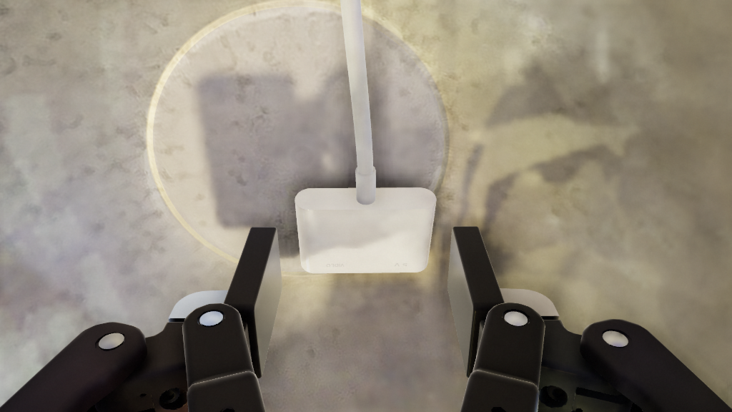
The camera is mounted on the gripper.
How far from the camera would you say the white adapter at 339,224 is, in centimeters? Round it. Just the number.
15
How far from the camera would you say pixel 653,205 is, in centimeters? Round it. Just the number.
13
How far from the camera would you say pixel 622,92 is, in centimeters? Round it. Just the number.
13
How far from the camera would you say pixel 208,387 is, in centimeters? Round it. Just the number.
9
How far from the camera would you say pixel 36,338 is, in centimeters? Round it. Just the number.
15
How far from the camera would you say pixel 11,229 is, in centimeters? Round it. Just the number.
14
